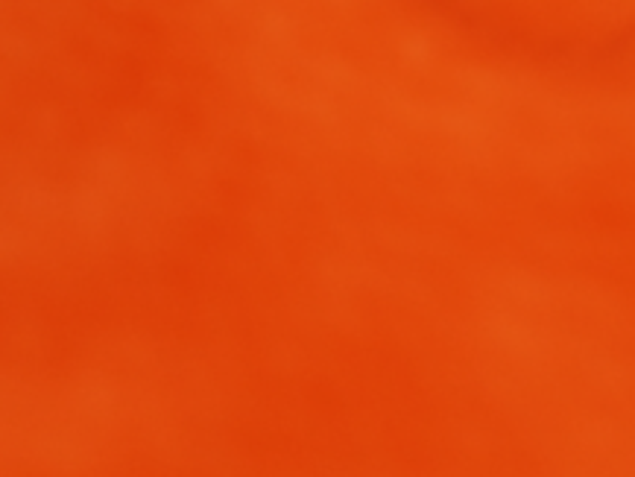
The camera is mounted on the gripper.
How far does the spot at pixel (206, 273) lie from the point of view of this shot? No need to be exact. about 0.09 m
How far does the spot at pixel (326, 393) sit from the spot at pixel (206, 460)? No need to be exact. about 0.01 m
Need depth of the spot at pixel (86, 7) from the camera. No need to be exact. about 0.10 m
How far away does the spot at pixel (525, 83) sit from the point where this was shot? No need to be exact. about 0.11 m
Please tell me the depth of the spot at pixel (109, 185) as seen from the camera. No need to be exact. about 0.10 m
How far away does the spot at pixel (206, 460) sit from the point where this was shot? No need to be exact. about 0.08 m
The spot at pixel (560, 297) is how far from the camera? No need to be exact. about 0.10 m
